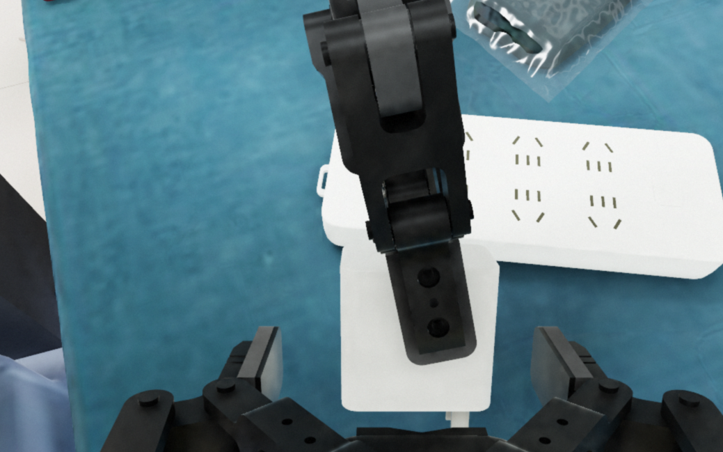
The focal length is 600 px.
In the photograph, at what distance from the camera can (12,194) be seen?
630 mm

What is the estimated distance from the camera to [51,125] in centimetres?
41.7

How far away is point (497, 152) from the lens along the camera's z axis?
14.33 inches

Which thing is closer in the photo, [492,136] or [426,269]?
[426,269]

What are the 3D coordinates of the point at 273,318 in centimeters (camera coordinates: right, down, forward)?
(-5.1, 5.3, 34.3)

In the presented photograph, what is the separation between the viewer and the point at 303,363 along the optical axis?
1.081ft

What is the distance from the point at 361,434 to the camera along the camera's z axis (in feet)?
0.456

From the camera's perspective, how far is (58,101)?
1.404 feet

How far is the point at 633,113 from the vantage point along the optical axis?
415mm

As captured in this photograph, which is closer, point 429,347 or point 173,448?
point 173,448

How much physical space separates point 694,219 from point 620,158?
0.055 meters

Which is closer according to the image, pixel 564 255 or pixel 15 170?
pixel 564 255

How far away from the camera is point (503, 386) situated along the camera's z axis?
321 millimetres

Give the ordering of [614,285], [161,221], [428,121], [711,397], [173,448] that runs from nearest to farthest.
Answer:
[428,121] → [173,448] → [711,397] → [614,285] → [161,221]

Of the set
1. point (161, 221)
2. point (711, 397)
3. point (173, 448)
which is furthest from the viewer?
point (161, 221)

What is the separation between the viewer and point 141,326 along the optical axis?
0.342 metres

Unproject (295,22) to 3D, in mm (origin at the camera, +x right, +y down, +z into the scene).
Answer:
(-51, -156, 464)

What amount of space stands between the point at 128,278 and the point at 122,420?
23.1 cm

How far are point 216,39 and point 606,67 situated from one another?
0.952 feet

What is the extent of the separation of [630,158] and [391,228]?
267 mm

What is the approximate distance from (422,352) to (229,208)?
0.234m

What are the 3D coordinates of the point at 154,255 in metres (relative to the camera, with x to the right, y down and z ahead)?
(-0.126, 0.018, 0.365)
